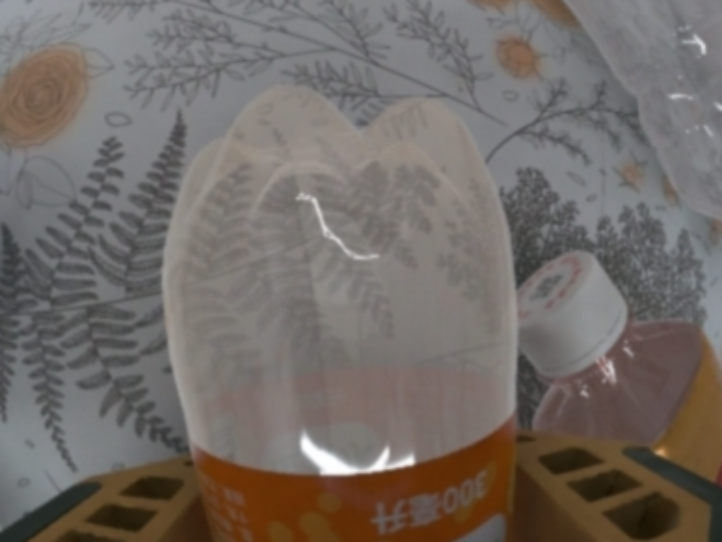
- farthest of the spot at x=531, y=129 and the clear plastic bottle at x=319, y=239: the spot at x=531, y=129
- the spot at x=525, y=211 z distance from camera: 13.1 centimetres
- measured depth of the spot at x=298, y=12: 12.2 centimetres
- the spot at x=518, y=41 depth (from camera): 14.1 centimetres
- camera-nearest of the spot at x=562, y=218 and the spot at x=159, y=205: the spot at x=159, y=205
- the spot at x=28, y=13 depth from viewpoint: 10.0 centimetres
